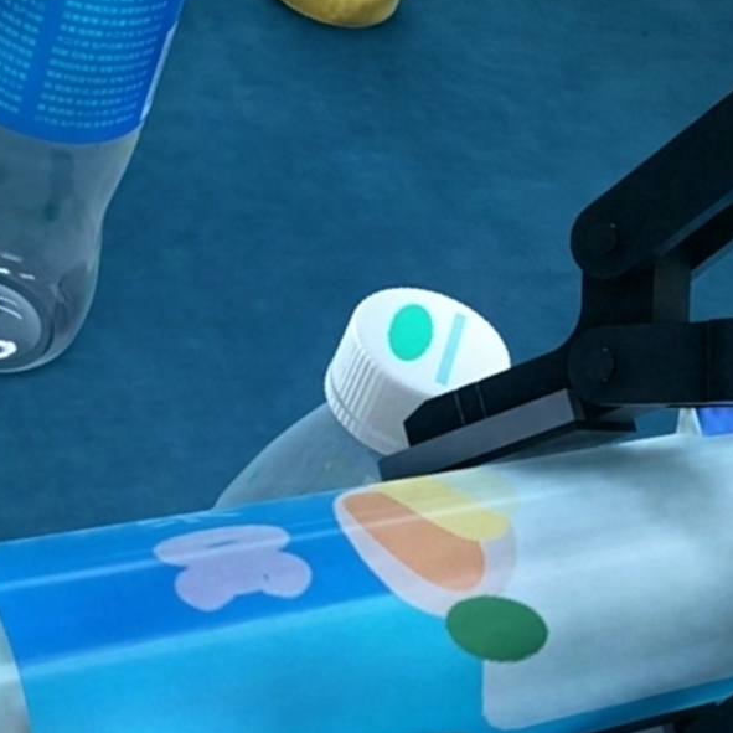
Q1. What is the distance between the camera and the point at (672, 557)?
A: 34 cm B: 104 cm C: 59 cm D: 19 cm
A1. A: 34 cm

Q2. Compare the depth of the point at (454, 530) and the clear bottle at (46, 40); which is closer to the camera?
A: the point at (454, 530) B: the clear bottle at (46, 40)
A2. A: the point at (454, 530)

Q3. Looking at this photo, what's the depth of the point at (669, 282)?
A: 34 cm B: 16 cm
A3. A: 34 cm

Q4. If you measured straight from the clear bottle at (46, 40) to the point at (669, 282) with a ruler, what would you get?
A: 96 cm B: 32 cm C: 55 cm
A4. B: 32 cm

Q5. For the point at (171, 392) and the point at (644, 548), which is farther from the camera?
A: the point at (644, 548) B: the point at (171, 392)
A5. B: the point at (171, 392)

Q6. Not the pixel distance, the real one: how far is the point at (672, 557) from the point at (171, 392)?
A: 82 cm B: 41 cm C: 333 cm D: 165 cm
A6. B: 41 cm

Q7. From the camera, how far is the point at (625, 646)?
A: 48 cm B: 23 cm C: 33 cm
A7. C: 33 cm

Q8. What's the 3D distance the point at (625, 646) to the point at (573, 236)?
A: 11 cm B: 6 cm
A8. B: 6 cm

